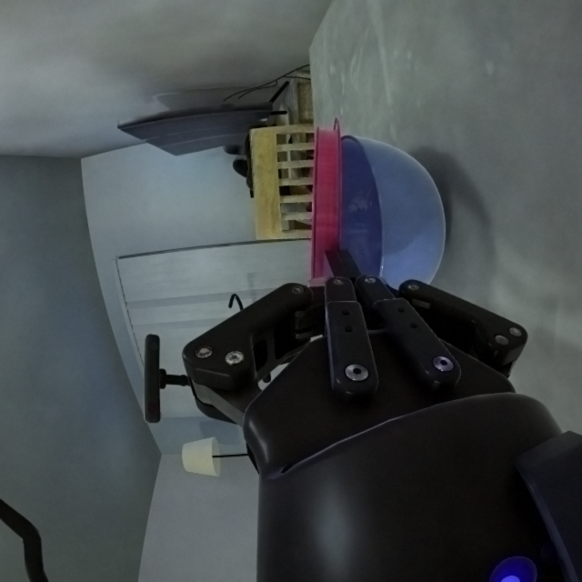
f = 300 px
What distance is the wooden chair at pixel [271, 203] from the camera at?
1064 mm
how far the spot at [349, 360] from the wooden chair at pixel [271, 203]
1047 mm
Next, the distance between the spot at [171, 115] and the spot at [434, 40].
1054 mm
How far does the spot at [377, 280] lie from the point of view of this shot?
124 mm
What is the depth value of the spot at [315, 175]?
164 mm
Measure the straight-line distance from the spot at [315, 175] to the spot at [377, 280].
77 mm
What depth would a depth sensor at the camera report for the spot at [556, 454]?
25 mm
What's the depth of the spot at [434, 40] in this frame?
158 mm
